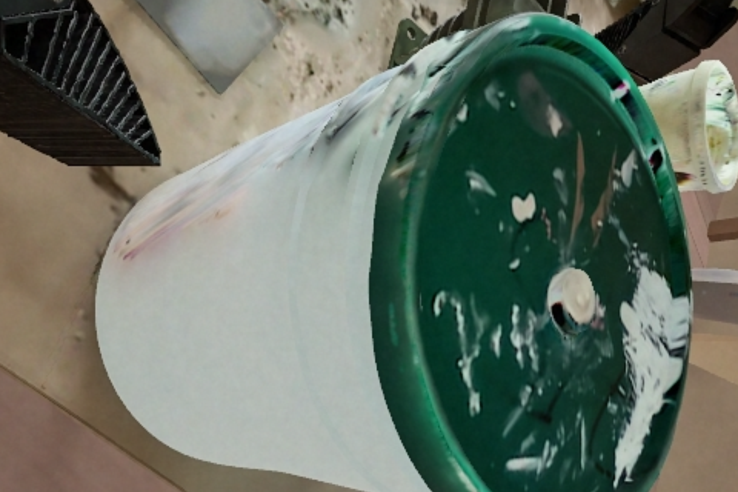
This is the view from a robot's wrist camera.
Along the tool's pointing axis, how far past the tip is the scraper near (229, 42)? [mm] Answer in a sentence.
Depth-wise, along the approach, the scraper near (229, 42) lies in front of the fingers by 203 mm.

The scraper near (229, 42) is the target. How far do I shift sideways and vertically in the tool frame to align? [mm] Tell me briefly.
The gripper should go 48 mm left and 181 mm up.

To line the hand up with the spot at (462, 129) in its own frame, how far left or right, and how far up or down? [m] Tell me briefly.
Shift 0.09 m right and 0.06 m up.

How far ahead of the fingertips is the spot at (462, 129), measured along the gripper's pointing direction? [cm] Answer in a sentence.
The along-axis distance from the fingertips to the spot at (462, 129) works out to 2 cm.

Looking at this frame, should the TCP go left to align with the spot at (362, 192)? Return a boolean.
False

